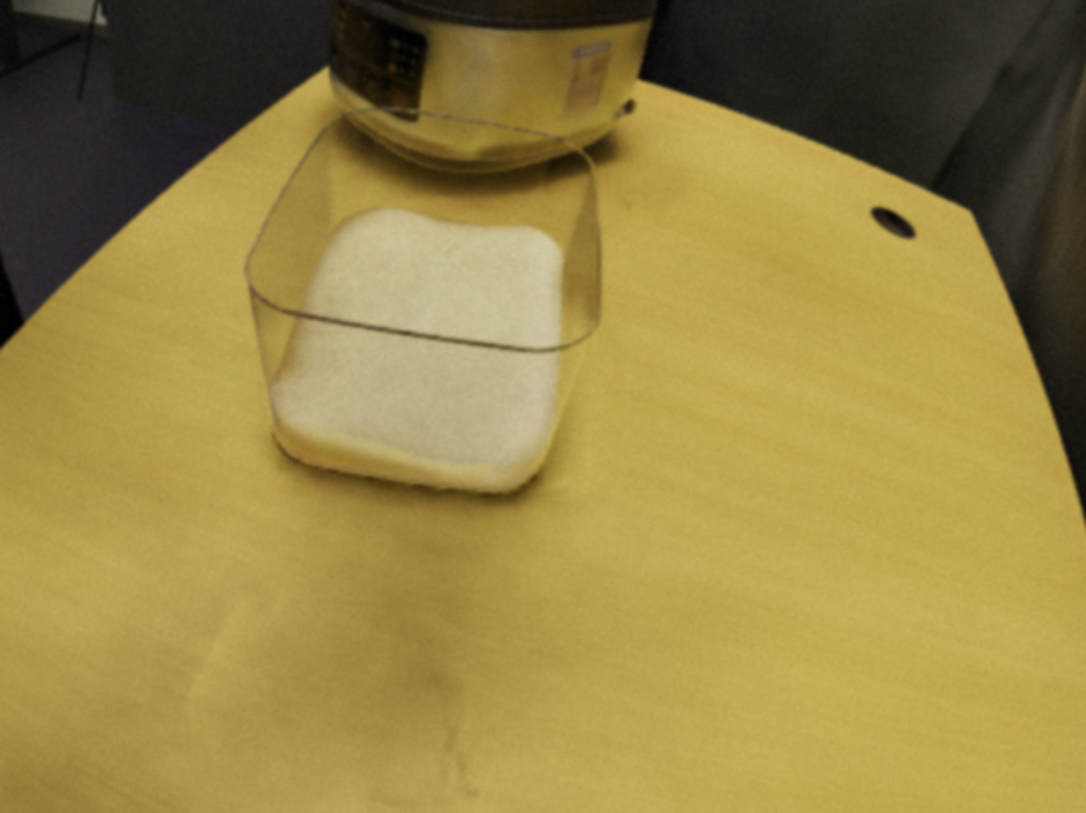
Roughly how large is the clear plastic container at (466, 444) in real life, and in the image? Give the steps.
Actual span ≈ 17.3 cm
Edge pixels: (244, 270), (595, 328)
Span in the image = √((595 − 244)² + (328 − 270)²) = 356 px
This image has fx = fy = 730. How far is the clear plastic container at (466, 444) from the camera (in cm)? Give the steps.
Distance = focal length × actual span / span in the image = 730 × 17.3 / 356 = 35.5 cm
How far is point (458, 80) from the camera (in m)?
0.49
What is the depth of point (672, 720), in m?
0.33
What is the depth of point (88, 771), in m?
0.25
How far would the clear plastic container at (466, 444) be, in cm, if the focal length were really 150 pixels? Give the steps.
Distance = focal length × actual span / span in the image = 150 × 17.3 / 356 = 7.3 cm
